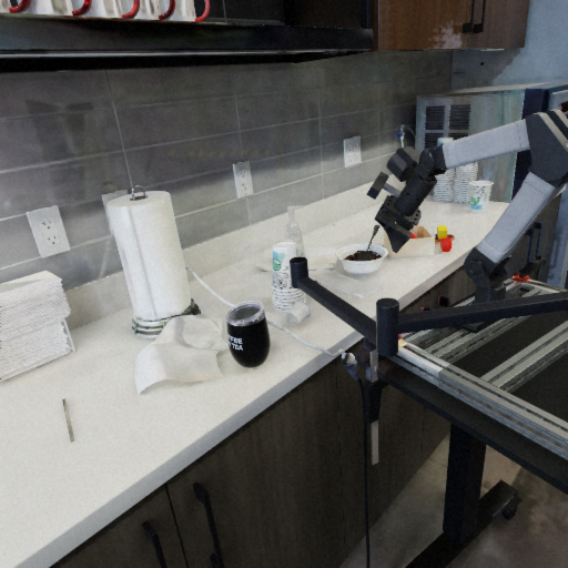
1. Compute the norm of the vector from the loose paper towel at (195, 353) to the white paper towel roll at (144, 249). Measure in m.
~0.26 metres
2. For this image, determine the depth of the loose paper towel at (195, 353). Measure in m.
~0.96 metres
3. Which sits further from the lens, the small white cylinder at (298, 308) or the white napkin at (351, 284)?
the white napkin
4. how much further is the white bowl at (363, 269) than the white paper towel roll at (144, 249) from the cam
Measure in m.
~0.29 metres
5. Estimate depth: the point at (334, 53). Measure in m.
~1.34 metres
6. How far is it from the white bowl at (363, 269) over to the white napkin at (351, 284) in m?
~0.07 metres
